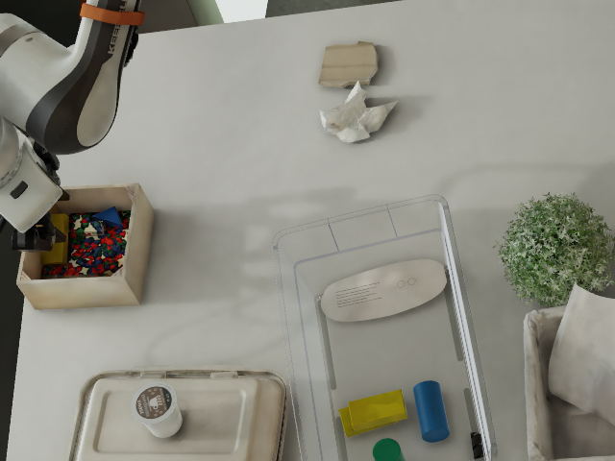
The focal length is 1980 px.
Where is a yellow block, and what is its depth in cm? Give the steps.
Location: (381, 408)
Endpoints: (350, 416), (405, 403)
Size in the image = sqrt((405 - 350)**2 + (416 - 403)**2) = 57 px
Actual size ~ 6.1 cm
Distance = focal length * actual size / size in the image = 1980 * 6.1 / 57 = 211.9 cm
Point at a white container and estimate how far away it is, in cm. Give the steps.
Location: (161, 416)
Endpoints: (149, 383), (161, 437)
Size in the image = sqrt((161 - 149)**2 + (437 - 383)**2) = 55 px
Actual size ~ 6.1 cm
Distance = focal length * actual size / size in the image = 1980 * 6.1 / 55 = 219.6 cm
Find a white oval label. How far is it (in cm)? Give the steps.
Location: (402, 297)
Endpoints: (324, 313), (445, 277)
Size in the image = sqrt((445 - 324)**2 + (313 - 277)**2) = 126 px
Actual size ~ 14.3 cm
Distance = focal length * actual size / size in the image = 1980 * 14.3 / 126 = 224.7 cm
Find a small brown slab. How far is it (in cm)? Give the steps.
Location: (339, 59)
Endpoints: (321, 68), (377, 61)
Size in the image = sqrt((377 - 321)**2 + (68 - 61)**2) = 56 px
Actual size ~ 7.0 cm
Distance = focal length * actual size / size in the image = 1980 * 7.0 / 56 = 247.5 cm
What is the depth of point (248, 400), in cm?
211.0
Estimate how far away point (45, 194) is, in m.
2.099
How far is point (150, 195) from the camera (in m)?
2.379
